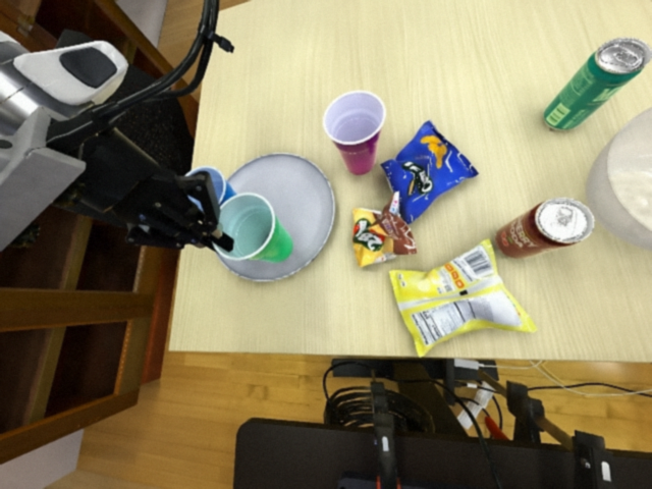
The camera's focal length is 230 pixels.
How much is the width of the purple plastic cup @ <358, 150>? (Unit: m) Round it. Around 0.09 meters, I'd say.
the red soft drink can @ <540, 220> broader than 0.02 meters Yes.
